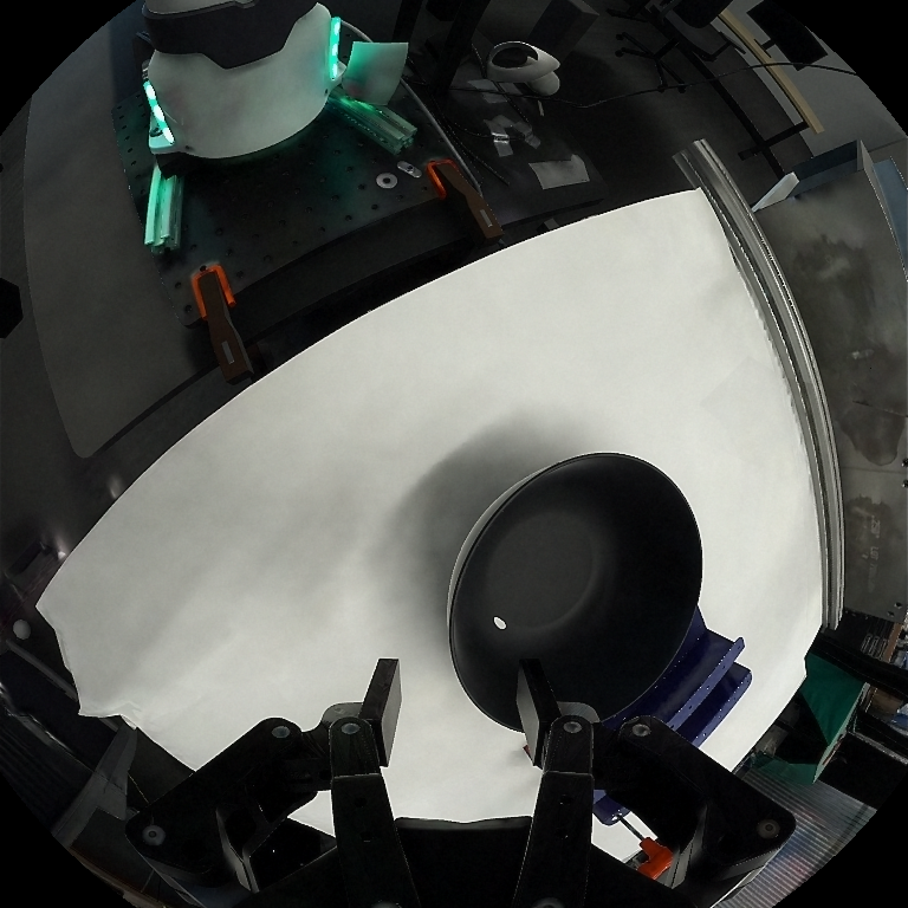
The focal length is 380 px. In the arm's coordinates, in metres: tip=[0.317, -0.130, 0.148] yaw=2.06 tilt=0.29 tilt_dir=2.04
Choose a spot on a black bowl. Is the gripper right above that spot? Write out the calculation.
Black bowl: pixel (634, 582)
Where the gripper would land: (410, 585)
Offset right in the picture ≈ 0.159 m
Offset up in the picture ≈ -0.013 m
Picture right, in the arm's axes = (cos(yaw), sin(yaw)) = (cos(2.06), sin(2.06)) = (-0.470, 0.883)
Picture up, in the arm's axes = (-sin(yaw), cos(yaw)) = (-0.883, -0.470)
Move = offset right × picture right + offset up × picture up = 0.159 × (-0.470, 0.883) + (-0.013) × (-0.883, -0.470) = (-0.063, 0.147) m
Goal = tip + move = (0.317, -0.130) + (-0.063, 0.147) = (0.254, 0.017) m
Distance to move = √((-0.063)² + 0.147²) = 0.160 m
Lined up (within 0.02 m)? 0.160 ≥ 0.02, so no
